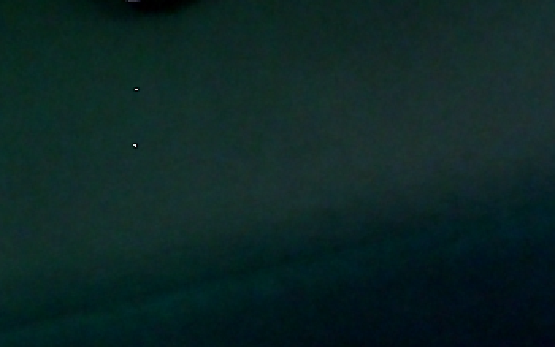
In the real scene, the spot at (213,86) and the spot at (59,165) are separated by 5 cm, point to point.
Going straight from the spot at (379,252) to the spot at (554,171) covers 6 cm.
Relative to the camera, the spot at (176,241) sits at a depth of 52 cm.
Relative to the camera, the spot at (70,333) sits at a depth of 50 cm.
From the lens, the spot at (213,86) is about 54 cm away.
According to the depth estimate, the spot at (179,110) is 53 cm from the camera.
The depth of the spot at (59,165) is 52 cm.
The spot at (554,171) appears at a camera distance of 53 cm.
